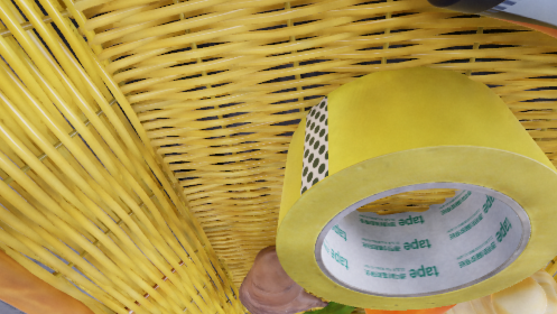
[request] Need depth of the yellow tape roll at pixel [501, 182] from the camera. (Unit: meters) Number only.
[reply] 0.084
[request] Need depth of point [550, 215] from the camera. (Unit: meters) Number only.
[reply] 0.091
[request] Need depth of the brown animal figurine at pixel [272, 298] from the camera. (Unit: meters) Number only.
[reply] 0.194
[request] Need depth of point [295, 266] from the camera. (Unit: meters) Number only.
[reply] 0.128
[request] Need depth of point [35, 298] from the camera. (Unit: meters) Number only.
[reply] 0.139
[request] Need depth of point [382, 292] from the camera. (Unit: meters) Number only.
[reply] 0.140
